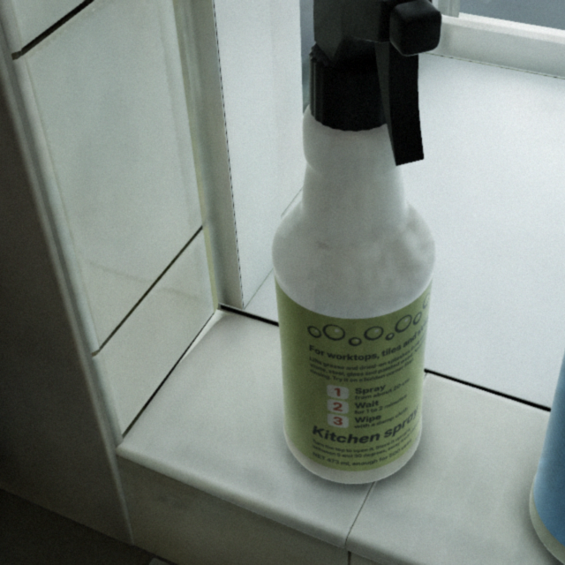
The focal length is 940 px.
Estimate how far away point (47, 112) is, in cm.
34.8
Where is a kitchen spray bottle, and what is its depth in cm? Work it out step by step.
Location: (338, 360)
Opposite edges: (275, 290), (429, 303)
Span in pixels = √((429 − 275)² + (303 − 290)²) = 155 px
True span ≈ 6.2 cm
Distance = focal length × true span / span in pixels = 940 × 6.2 / 155 = 37.6 cm
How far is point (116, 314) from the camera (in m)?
0.434
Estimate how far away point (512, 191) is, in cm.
59.5
